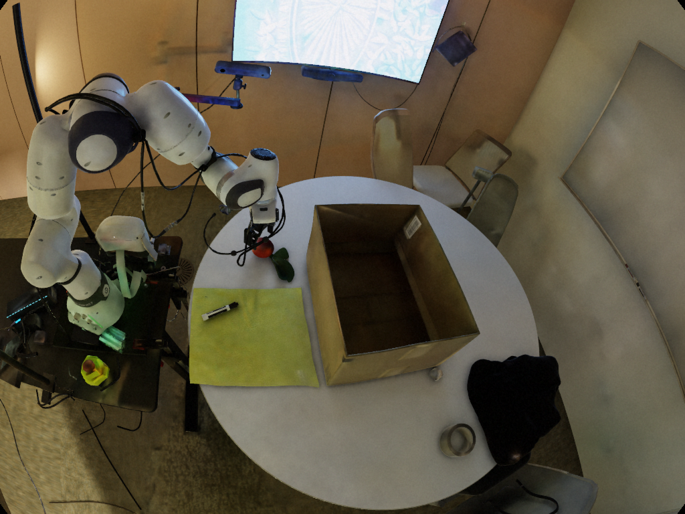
What's the camera's distance to the brown cardboard box near (x=380, y=320)? -> 0.932 m
Is the black clothing near (x=522, y=406) farther from the camera than the point at (x=174, y=400)? Return a boolean. -> false
Depth estimate for the headset near (x=130, y=249), please. -> 0.695 m
what depth is the chair near (x=487, y=205) at -> 1.490 m
